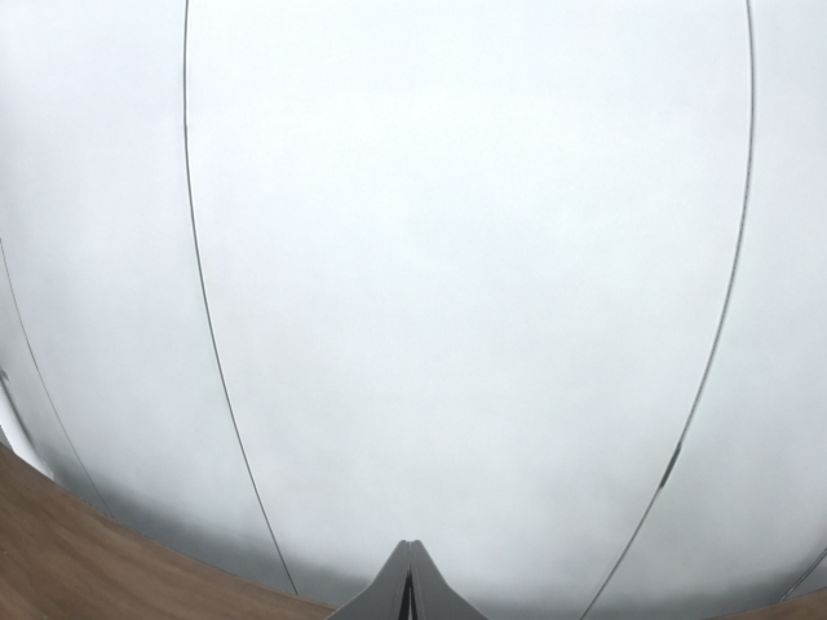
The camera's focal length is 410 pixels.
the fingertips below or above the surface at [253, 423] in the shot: Below.
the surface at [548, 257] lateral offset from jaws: 0.084 meters to the right.
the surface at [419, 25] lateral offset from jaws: 0.005 meters to the right.
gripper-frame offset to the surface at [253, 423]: 0.152 meters to the left, then 0.146 meters down, then 0.218 meters forward.
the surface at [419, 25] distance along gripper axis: 0.191 meters.
